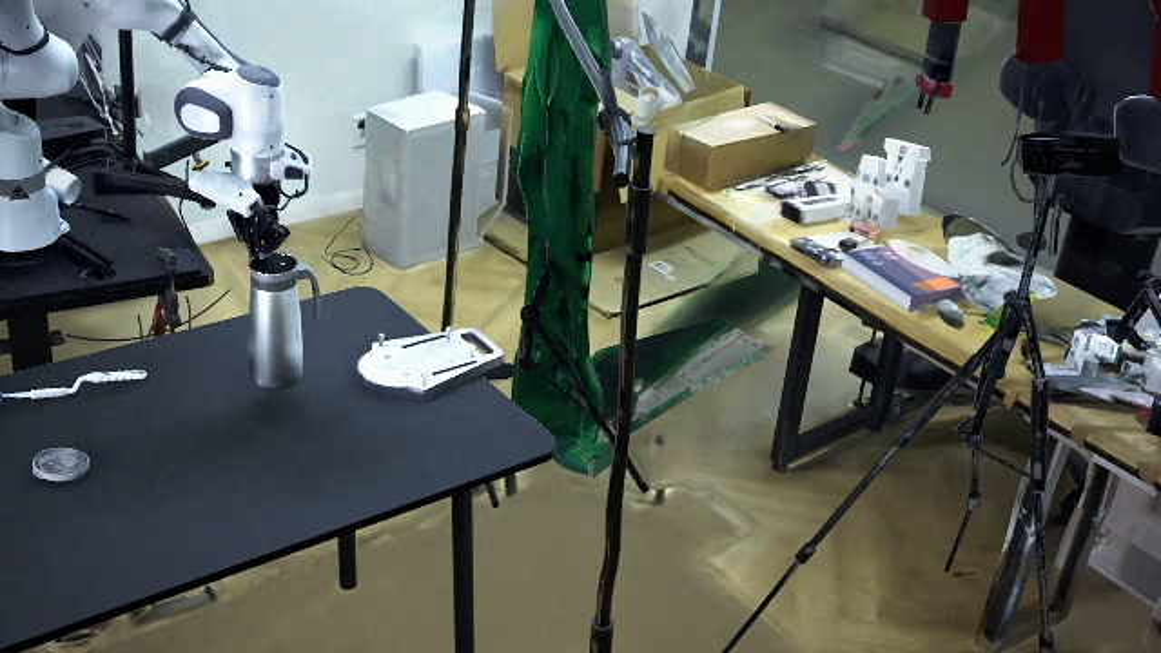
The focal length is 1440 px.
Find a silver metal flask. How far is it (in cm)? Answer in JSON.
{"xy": [282, 334], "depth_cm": 248.4}
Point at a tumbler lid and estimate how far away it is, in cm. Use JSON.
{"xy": [55, 465], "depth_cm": 234.6}
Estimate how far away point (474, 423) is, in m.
2.589
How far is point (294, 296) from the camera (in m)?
2.475
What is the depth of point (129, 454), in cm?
241.4
